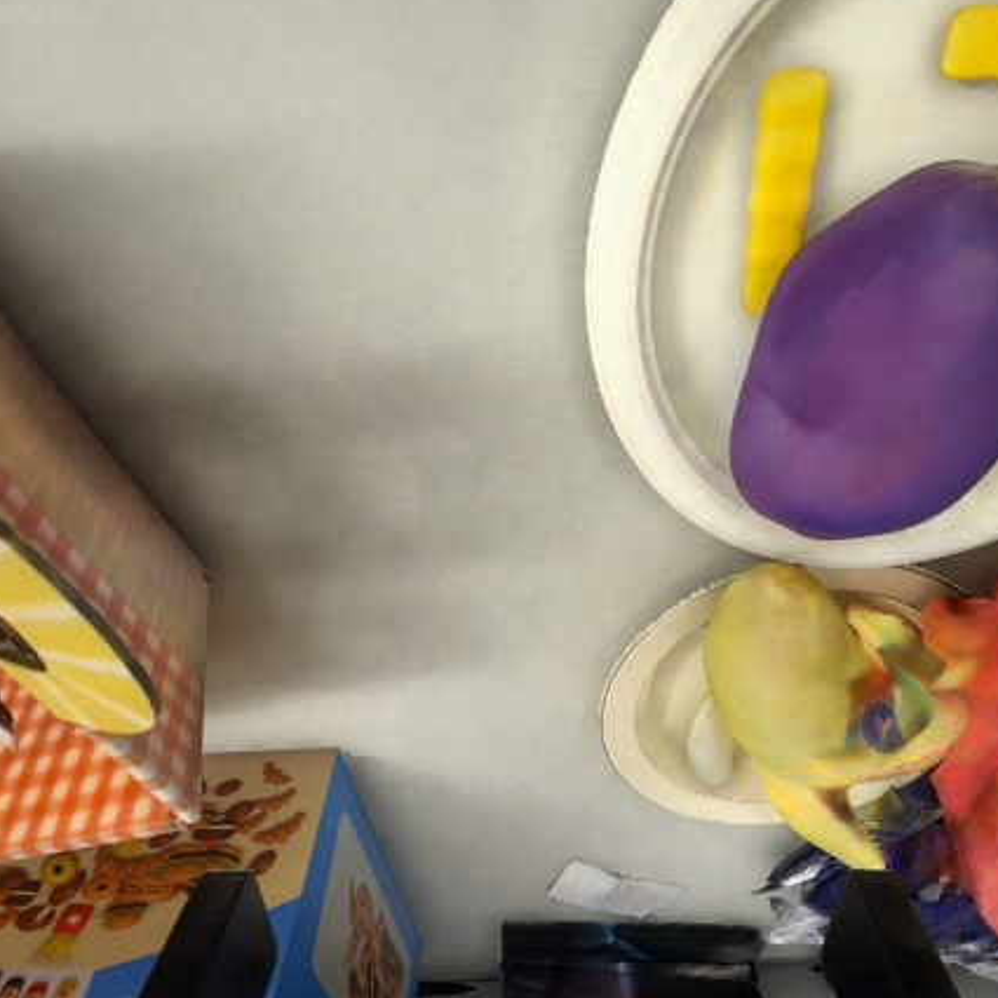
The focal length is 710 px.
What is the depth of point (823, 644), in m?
0.22
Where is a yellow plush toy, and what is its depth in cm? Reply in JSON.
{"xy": [801, 707], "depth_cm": 22.1}
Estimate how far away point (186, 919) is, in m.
0.10
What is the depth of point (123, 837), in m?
0.20
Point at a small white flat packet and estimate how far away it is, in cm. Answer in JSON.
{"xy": [576, 874], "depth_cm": 40.4}
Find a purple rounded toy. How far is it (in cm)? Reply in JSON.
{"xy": [945, 250], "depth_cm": 14.2}
